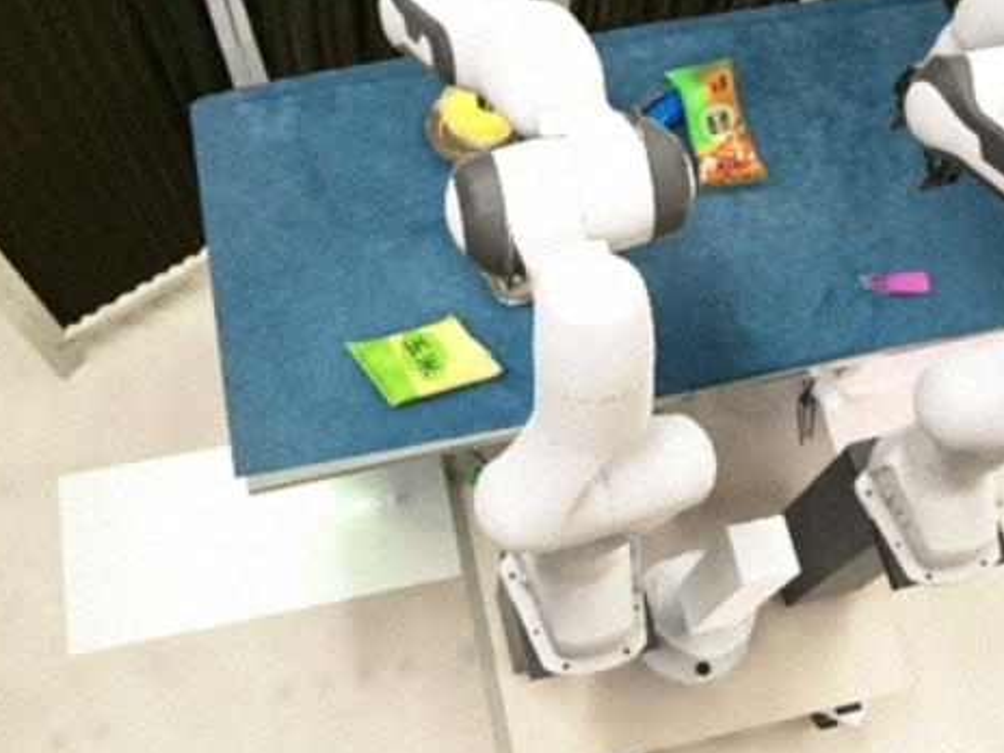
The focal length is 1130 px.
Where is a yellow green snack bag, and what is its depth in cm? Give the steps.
Location: (423, 364)
Edge pixels: (415, 329), (434, 393)
Size in the image = sqrt((434 - 415)^2 + (393 - 329)^2) = 67 px
Physical size: about 9.8 cm
Depth = focal length * physical size / size in the image = 1130 * 9.8 / 67 = 165.3 cm
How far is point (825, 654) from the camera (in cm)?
198.8
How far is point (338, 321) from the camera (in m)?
1.60
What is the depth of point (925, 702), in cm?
216.6
